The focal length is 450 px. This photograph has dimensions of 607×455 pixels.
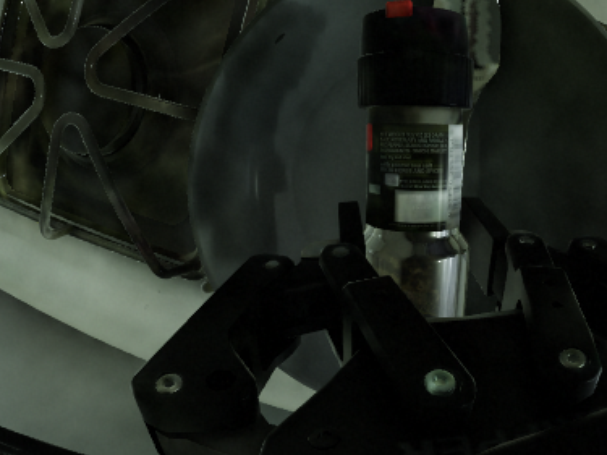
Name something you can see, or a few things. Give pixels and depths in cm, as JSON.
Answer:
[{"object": "jar", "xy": [402, 44], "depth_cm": 13.0}]

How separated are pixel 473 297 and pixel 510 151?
7.6cm

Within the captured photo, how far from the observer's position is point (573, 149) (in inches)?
7.46

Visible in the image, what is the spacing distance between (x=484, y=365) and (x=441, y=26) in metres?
0.101

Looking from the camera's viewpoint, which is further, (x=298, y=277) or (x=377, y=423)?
(x=298, y=277)

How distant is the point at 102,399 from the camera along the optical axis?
29.9 centimetres

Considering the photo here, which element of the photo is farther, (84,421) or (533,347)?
(84,421)

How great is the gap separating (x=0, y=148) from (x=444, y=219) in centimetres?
28.5

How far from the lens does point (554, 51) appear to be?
17.1 cm

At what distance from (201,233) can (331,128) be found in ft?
0.258

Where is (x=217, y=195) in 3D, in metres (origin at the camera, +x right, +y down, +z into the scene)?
(-0.039, -0.014, 0.206)

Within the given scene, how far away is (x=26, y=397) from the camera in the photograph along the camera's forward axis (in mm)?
270

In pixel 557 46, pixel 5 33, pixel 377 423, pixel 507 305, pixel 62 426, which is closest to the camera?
pixel 377 423

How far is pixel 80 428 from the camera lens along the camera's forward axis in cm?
26.4

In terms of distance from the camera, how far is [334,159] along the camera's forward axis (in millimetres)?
217

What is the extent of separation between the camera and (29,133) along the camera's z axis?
1.051 feet

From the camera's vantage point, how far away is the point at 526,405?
0.231ft

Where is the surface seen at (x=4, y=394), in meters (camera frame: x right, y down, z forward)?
(-0.213, 0.124, 0.263)
